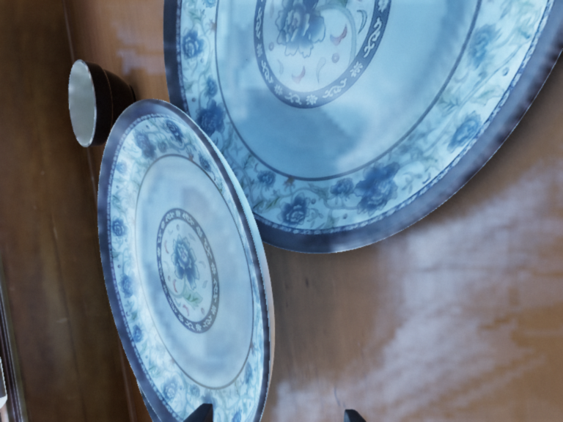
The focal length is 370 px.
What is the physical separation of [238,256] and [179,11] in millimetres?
128

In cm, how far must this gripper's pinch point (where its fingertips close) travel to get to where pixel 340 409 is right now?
7.1

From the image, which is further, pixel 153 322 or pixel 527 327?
pixel 153 322

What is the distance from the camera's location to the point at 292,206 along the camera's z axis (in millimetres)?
154

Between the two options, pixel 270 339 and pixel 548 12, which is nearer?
pixel 548 12

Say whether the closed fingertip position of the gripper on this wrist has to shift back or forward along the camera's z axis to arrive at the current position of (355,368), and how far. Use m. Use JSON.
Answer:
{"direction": "forward", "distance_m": 0.051}

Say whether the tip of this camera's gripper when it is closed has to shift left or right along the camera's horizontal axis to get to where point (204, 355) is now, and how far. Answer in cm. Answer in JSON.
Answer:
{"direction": "left", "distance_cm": 4.0}

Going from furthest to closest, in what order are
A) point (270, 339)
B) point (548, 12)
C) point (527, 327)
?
point (270, 339), point (527, 327), point (548, 12)

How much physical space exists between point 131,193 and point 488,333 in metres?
0.205

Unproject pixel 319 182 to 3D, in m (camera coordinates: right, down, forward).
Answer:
(0.015, -0.011, 0.147)

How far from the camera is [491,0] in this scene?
96 mm

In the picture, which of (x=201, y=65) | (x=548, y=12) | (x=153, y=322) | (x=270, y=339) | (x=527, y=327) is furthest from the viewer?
(x=153, y=322)

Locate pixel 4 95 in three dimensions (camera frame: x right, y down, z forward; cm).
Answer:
(-24.0, -10.0, 32.4)

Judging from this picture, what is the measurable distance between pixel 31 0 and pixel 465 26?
39.8 cm

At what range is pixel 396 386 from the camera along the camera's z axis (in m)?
0.142

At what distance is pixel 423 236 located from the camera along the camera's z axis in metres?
0.127

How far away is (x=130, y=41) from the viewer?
0.274 m

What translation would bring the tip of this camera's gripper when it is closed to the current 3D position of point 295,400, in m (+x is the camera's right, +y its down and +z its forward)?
(0.008, 0.034, 0.081)

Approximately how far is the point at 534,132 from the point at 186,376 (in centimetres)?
20.4

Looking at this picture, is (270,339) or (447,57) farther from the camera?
(270,339)

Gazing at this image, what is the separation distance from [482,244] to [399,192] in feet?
0.096

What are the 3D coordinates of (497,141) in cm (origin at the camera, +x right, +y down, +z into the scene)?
(5.0, -1.6, 8.7)

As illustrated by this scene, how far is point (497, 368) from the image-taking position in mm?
114

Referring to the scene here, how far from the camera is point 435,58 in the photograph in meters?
0.110

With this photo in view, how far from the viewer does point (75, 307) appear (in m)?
0.343

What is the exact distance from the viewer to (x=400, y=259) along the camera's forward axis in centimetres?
13.4

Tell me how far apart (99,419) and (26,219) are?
0.194 metres
